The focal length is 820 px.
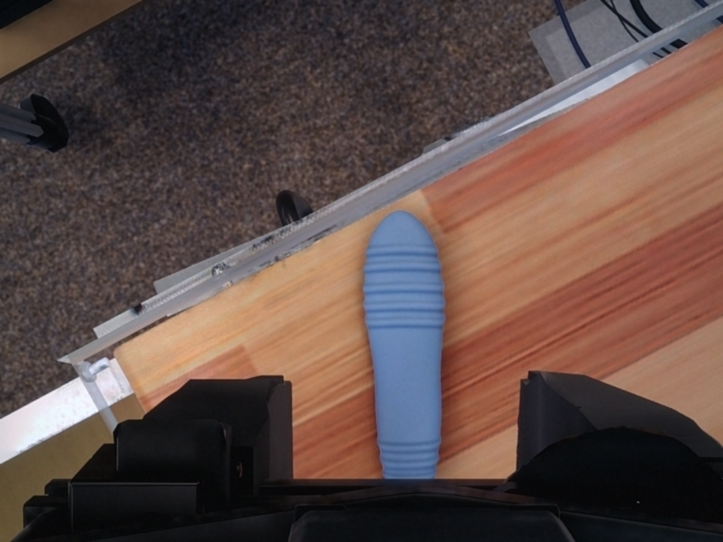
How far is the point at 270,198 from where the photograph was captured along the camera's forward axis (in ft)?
2.51

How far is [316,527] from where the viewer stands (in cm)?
7.9

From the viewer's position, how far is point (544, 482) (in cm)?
9.4

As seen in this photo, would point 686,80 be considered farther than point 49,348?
No

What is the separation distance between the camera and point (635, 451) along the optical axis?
0.09 meters

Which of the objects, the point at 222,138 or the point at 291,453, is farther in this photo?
the point at 222,138

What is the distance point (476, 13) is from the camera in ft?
2.48

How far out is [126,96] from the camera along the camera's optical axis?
29.99 inches

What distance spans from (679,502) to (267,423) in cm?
5.3

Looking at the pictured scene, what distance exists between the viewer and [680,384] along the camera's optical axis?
0.800 feet

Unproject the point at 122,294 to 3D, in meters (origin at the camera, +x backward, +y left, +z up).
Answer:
(-0.771, 0.224, -0.022)

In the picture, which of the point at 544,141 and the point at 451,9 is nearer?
the point at 544,141

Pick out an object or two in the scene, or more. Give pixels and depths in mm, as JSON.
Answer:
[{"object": "blue handled metal spoon", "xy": [399, 388], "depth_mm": 236}]

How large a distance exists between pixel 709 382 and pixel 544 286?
2.23 inches

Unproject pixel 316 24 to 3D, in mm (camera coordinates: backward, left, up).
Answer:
(-757, 41, 227)

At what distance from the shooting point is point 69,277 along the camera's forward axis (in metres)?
0.77

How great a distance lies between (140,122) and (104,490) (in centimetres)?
70.8

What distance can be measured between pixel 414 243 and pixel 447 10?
0.58 m
